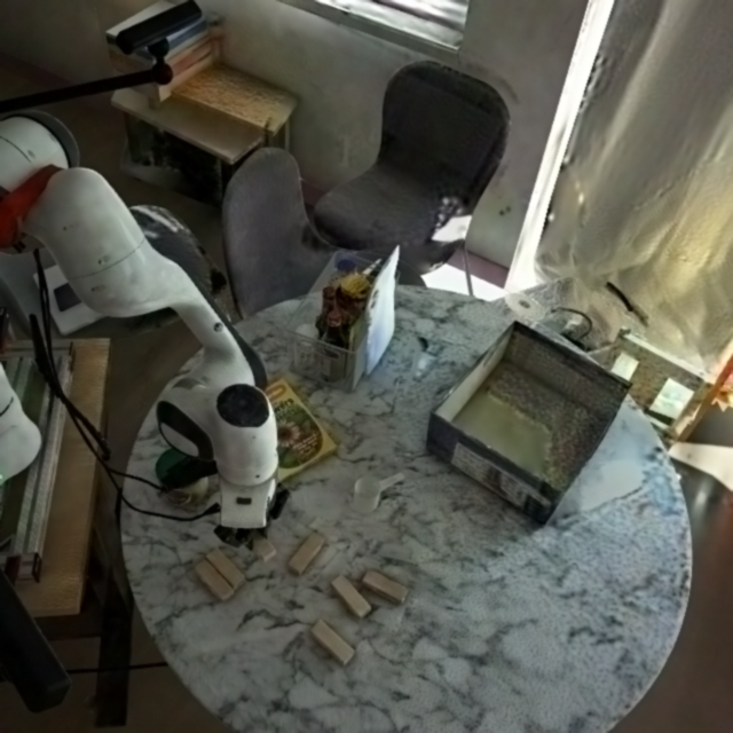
**Tell me whether the wooden block at (x=361, y=606) is closer to the camera than the wooden furniture at (x=260, y=111). (yes/no)**
yes

**Find the distance between the wooden furniture at (x=260, y=111) and the chair at (x=420, y=181). (Unit: meters) A rough figure will do.**
approx 0.6m

**Taking depth into account, what's the distance between the wooden block at (x=361, y=606) and the dark blue open box at (x=552, y=410) in meters? A rough figure will do.**
Roughly 0.6m.

